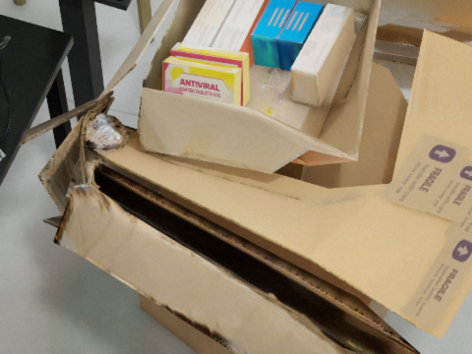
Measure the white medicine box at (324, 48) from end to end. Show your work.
True size: about 15.5 cm
Edges: (298, 101), (347, 6)
Size in pixels = sqrt((347 - 298)^2 + (101 - 6)^2) = 107 px
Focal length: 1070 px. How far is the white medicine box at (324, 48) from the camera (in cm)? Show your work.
Depth = focal length * true size / size in pixels = 1070 * 15.5 / 107 = 155.0 cm
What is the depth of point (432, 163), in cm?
135.4
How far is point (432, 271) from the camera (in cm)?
124.8
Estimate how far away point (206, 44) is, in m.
1.466
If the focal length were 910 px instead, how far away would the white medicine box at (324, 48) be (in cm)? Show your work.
Depth = focal length * true size / size in pixels = 910 * 15.5 / 107 = 131.8 cm
